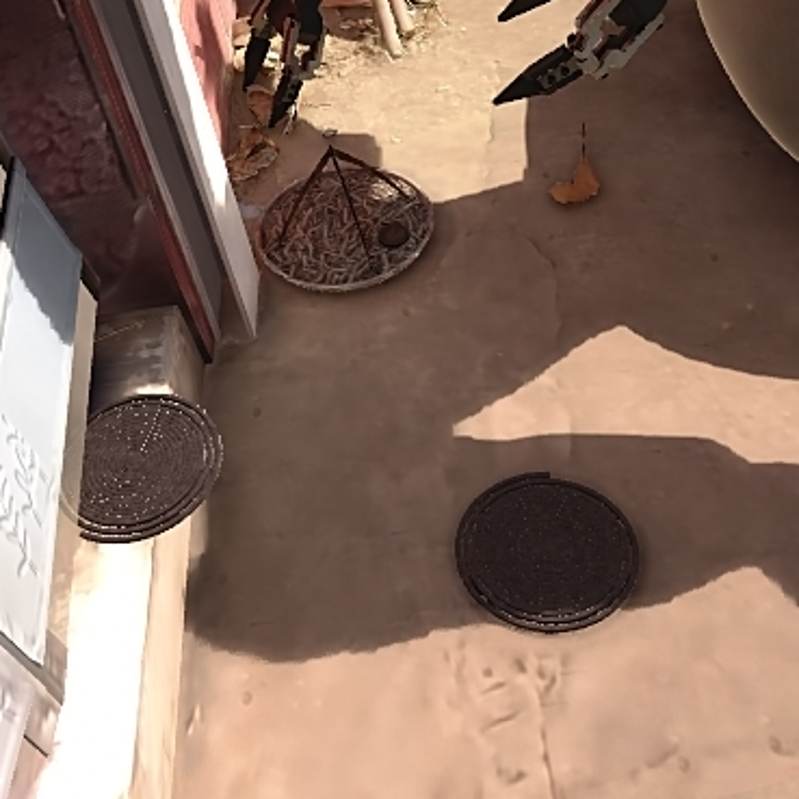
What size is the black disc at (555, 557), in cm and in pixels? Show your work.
Real size ≈ 12.3 cm
Endpoints: (459, 523), (634, 585)
Apparent size = √((634 - 459)² + (585 - 523)²) = 186 px
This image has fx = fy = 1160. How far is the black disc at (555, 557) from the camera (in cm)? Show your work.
Distance = focal length · real size / apparent size = 1160 · 12.3 / 186 = 76.7 cm
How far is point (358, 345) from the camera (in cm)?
96.4
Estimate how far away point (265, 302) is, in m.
1.020
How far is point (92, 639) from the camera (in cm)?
73.7
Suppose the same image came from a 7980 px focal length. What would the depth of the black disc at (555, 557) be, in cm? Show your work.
Distance = focal length · real size / apparent size = 7980 · 12.3 / 186 = 527.7 cm
